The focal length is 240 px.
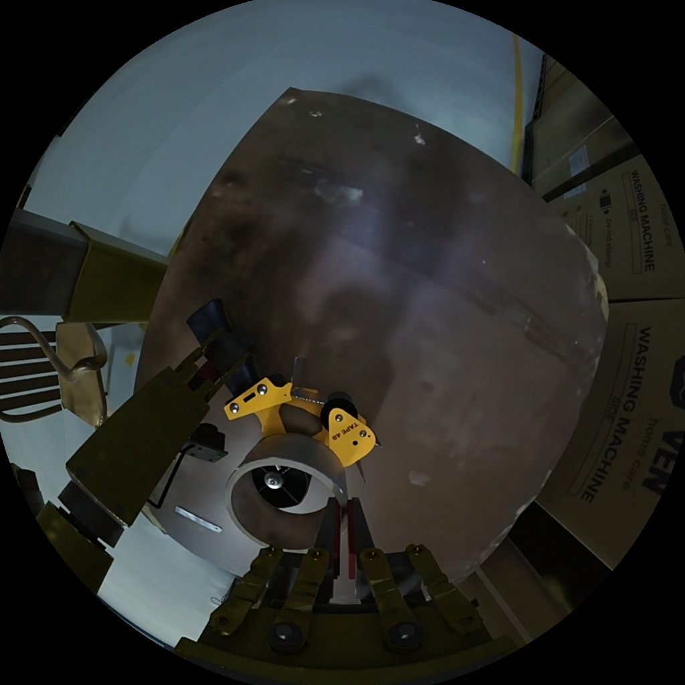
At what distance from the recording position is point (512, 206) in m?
0.272

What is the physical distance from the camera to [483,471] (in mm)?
295

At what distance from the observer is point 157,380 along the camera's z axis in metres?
0.115

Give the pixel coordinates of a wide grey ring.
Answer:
[277, 531]

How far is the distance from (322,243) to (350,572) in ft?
0.988

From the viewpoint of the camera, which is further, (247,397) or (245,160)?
(245,160)

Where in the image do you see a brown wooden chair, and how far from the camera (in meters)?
[71, 358], 0.593 meters

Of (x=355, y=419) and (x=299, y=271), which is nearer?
(x=355, y=419)

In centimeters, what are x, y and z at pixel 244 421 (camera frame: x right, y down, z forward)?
(-12.6, 10.2, 28.6)

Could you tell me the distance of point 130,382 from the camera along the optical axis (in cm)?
101.9

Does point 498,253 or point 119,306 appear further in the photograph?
point 119,306

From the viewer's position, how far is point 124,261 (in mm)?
280

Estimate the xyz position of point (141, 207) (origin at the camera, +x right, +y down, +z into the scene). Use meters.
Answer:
(-1.218, -0.821, 0.957)

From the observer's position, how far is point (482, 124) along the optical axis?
943mm

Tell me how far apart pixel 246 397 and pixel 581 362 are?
0.526 meters

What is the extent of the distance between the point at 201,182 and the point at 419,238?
131.2 cm

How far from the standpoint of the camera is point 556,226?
0.273 m

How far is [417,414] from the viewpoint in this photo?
0.287 meters

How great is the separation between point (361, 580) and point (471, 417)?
27.7 cm
